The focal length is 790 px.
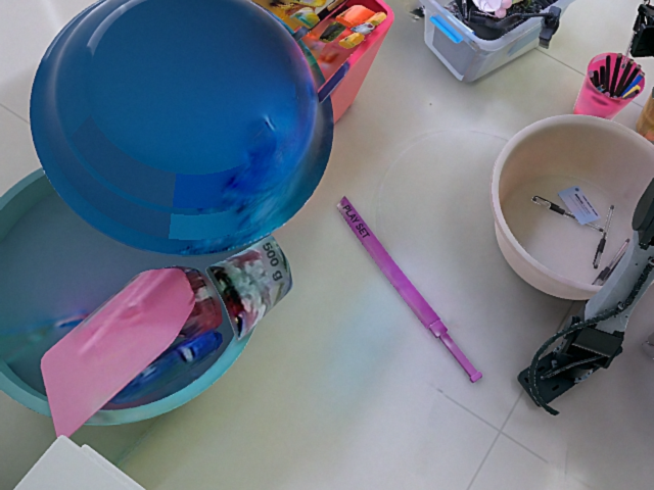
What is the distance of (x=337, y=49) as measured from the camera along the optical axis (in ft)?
4.723

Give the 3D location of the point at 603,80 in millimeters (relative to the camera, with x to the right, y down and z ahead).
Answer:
(569, -340, 1632)

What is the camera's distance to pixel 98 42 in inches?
46.28

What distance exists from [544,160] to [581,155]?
74mm

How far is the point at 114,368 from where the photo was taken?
1161 mm

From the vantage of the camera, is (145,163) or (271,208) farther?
(271,208)

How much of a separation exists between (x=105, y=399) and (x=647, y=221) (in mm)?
817

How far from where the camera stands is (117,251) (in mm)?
1310

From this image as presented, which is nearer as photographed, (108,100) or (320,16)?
(108,100)

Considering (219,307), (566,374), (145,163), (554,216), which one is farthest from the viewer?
(554,216)

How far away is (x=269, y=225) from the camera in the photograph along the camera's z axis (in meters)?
1.277

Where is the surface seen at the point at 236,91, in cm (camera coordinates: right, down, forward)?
(-13.6, -23.2, 119.4)

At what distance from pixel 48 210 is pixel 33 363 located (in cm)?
26.7

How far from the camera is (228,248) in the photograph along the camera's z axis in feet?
4.119

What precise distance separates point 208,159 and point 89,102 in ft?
0.627

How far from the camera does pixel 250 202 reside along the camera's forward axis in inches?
47.94

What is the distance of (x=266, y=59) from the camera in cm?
122.0

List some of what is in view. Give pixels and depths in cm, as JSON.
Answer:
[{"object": "beige basin", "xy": [529, 169], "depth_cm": 157.6}, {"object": "pink cup", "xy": [609, 110], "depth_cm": 158.8}, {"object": "pink bag", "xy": [105, 353], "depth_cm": 116.9}, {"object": "clear storage box", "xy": [451, 48], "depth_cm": 165.3}, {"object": "blue plastic tub", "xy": [213, 174], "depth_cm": 116.0}, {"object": "purple stick", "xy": [412, 291], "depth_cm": 146.7}]
